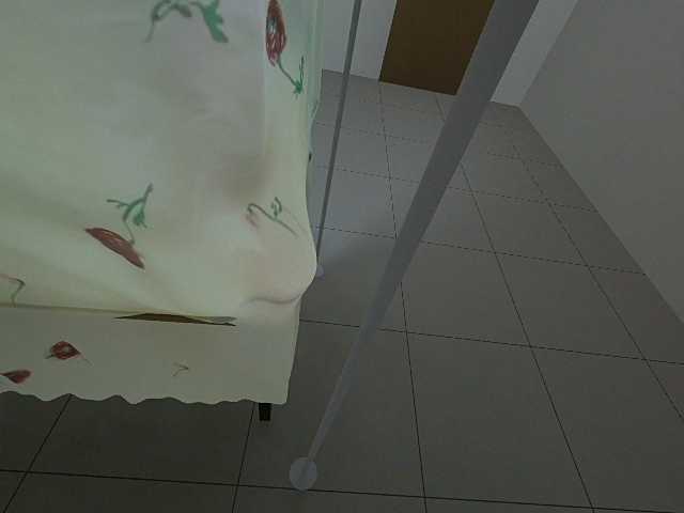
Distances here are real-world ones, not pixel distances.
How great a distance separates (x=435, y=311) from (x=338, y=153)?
137.8 centimetres

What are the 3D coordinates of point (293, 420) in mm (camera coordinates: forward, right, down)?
(1151, -172, 579)

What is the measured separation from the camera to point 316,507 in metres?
1.002

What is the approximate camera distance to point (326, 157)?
230.8cm

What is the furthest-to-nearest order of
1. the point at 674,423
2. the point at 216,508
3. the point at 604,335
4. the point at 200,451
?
the point at 604,335
the point at 674,423
the point at 200,451
the point at 216,508

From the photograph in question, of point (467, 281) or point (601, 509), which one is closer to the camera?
point (601, 509)

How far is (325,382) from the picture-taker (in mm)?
1259

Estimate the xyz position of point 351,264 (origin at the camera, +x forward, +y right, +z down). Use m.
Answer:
(1.680, 0.047, 0.041)

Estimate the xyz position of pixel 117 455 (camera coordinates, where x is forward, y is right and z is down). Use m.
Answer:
(1.005, -0.693, 0.614)

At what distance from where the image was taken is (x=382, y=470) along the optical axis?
1094mm

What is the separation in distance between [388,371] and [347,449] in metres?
0.332

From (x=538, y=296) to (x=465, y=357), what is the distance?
0.642 meters

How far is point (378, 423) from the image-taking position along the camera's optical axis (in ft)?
3.907

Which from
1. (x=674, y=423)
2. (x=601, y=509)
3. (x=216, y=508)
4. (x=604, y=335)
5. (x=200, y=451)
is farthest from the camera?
(x=604, y=335)

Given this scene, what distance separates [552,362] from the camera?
148.6 cm

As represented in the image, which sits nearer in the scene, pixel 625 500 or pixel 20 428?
pixel 20 428

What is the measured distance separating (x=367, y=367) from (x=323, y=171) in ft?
4.445

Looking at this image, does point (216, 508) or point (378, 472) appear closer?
point (216, 508)

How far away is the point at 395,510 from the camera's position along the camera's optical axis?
1.029 meters

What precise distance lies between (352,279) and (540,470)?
1034 mm

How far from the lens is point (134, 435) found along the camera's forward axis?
1046 millimetres

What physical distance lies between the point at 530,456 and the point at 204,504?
112.5 centimetres

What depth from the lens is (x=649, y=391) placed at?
4.819 ft
